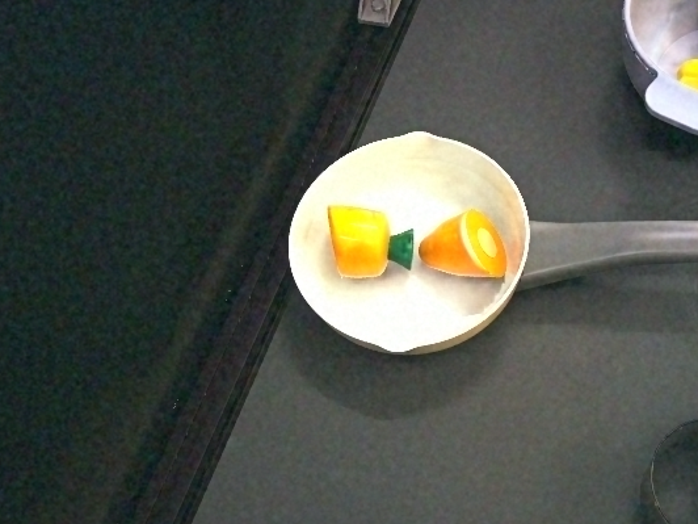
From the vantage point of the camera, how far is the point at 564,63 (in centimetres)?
46.5

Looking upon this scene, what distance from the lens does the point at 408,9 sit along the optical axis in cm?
50.2

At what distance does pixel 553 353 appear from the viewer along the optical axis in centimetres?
38.3

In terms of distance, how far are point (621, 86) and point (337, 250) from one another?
19.1cm

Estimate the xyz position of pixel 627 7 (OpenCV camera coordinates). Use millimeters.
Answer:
(139, -127, 405)

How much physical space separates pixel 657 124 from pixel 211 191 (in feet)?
0.787

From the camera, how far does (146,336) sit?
348mm

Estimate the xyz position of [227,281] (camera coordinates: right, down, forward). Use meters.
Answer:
(-0.063, 0.010, 0.419)

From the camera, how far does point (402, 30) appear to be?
491 mm

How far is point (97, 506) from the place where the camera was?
34.4cm

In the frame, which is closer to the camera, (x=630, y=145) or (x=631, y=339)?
(x=631, y=339)

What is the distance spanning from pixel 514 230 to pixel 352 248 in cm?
8.1

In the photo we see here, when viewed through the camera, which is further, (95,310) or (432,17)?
(432,17)

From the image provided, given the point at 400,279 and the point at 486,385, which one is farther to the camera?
the point at 400,279

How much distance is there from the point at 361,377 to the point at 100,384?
0.417 ft

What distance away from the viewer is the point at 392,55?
0.484m

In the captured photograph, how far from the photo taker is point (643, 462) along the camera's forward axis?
0.353 m
